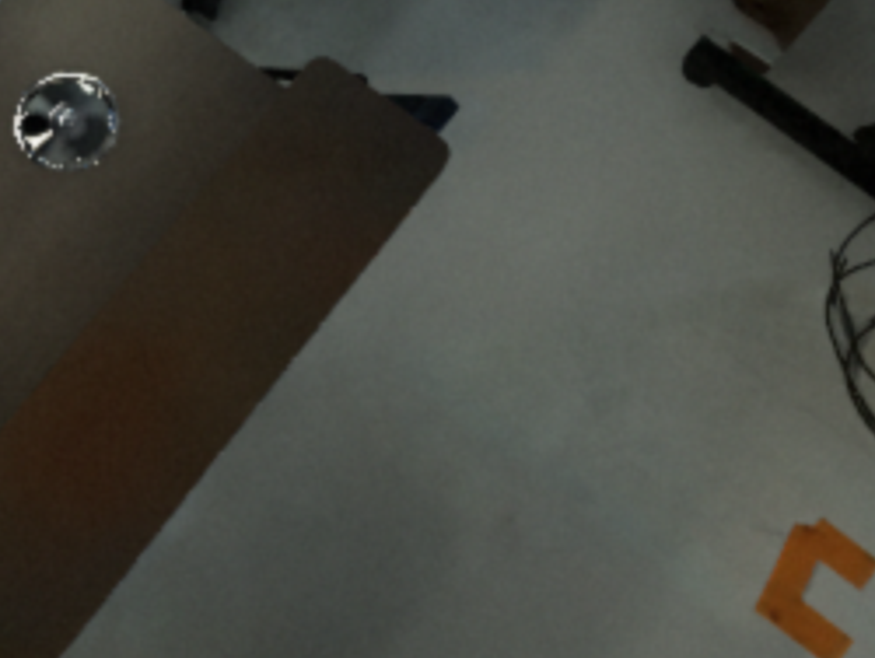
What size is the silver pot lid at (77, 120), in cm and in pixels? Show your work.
Physical size: about 9.6 cm
Opposite edges: (14, 120), (119, 120)
Apparent size = 119 - 14 = 105 px
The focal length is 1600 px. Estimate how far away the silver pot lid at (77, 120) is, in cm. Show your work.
Distance = focal length * physical size / apparent size = 1600 * 9.6 / 105 = 146.3 cm
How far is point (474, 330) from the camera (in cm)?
214.2
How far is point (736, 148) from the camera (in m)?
2.237
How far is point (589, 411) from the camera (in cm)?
210.4
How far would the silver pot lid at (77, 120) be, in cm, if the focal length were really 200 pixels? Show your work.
Distance = focal length * physical size / apparent size = 200 * 9.6 / 105 = 18.3 cm
